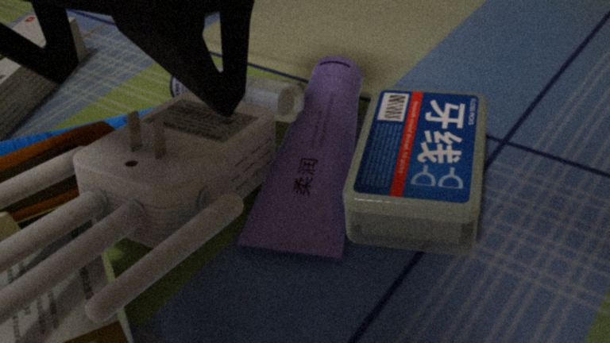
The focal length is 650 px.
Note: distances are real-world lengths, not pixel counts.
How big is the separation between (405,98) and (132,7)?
17.0 centimetres

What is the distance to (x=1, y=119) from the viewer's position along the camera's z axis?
1.208ft

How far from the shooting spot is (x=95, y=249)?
0.236 m

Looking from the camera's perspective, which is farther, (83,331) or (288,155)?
(288,155)

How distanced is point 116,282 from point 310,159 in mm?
120

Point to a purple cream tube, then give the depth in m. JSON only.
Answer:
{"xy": [326, 120], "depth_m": 0.318}

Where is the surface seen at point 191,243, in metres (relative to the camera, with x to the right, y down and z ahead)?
(-0.041, 0.026, 0.238)

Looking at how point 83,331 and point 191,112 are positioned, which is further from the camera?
point 191,112

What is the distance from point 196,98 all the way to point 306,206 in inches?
3.23

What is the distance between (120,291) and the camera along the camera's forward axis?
21.1 cm

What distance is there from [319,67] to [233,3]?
12.2cm

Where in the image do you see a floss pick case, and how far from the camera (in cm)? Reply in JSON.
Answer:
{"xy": [434, 183], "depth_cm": 26.8}

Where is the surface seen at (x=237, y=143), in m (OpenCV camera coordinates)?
(-0.029, -0.012, 0.283)

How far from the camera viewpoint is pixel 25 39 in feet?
0.859

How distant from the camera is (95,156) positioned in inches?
10.68

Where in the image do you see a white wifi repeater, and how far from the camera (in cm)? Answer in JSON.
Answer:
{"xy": [202, 173], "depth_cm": 26.3}

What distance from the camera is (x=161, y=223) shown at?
0.845ft

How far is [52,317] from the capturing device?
22.7 cm

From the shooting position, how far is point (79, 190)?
27.4 cm

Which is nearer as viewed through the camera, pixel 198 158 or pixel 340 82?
pixel 198 158
